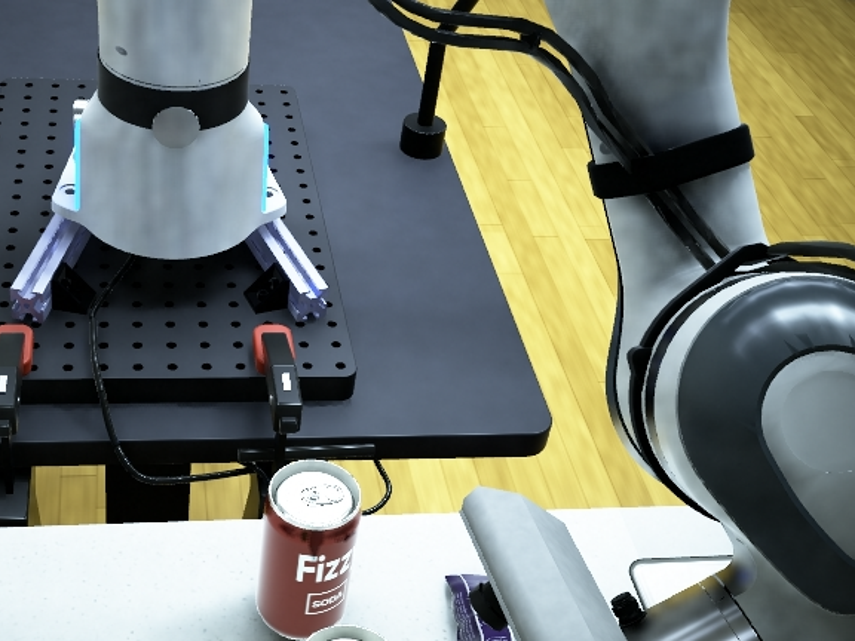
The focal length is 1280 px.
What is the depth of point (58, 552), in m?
0.806
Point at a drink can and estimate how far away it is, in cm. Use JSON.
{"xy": [319, 508], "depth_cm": 72.0}
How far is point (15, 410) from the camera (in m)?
0.852
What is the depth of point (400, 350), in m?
1.035
